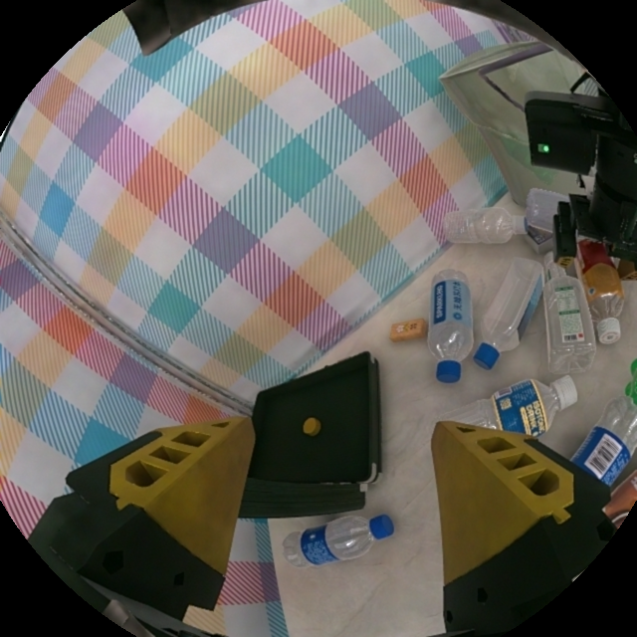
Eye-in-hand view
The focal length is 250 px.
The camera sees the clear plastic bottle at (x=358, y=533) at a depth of 21.1 centimetres.
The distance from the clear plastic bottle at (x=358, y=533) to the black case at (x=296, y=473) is 18.6 centimetres.
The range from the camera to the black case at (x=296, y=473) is 37.5 centimetres.
